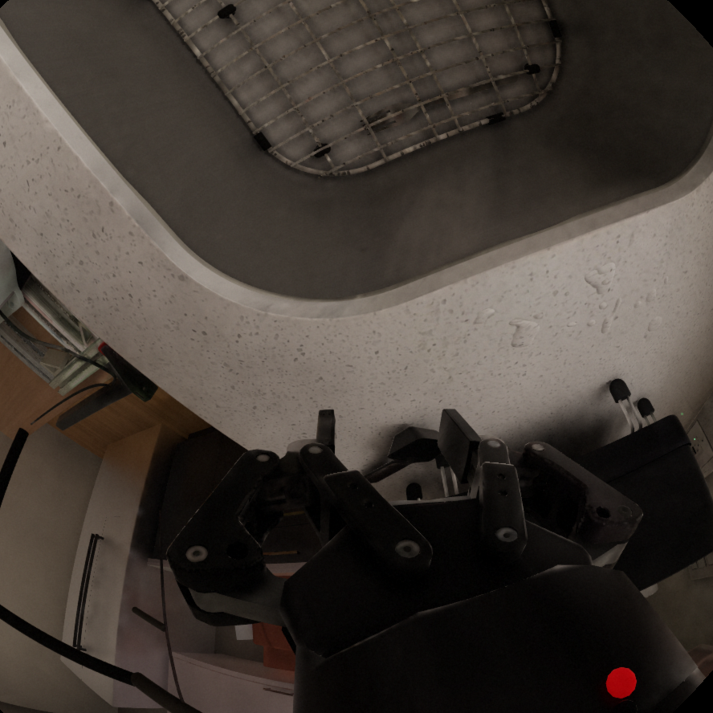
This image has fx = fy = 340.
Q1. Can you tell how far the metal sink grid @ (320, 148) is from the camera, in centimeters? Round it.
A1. 30

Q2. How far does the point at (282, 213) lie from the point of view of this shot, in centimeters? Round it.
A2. 29

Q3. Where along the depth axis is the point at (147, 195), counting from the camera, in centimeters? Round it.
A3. 15

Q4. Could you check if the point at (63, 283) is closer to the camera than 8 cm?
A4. no

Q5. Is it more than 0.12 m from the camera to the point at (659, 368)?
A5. yes

